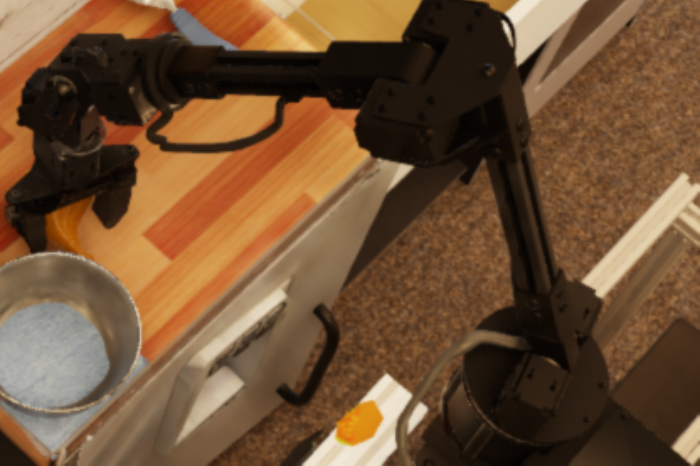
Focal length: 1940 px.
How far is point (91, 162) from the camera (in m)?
1.30
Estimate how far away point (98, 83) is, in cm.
118.0
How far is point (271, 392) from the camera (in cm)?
181.6
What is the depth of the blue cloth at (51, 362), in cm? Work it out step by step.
Real size ≈ 7.7 cm
Opposite edges: (24, 307), (71, 403)
Apparent size = √((71 − 24)² + (403 − 307)²) = 107 px
Depth = focal length × real size / apparent size = 1940 × 7.7 / 107 = 139.6 cm
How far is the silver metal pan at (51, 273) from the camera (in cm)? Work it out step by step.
Real size ≈ 11.3 cm
Opposite edges: (16, 259), (90, 407)
Apparent size = √((90 − 16)² + (407 − 259)²) = 165 px
Depth = focal length × real size / apparent size = 1940 × 11.3 / 165 = 132.9 cm
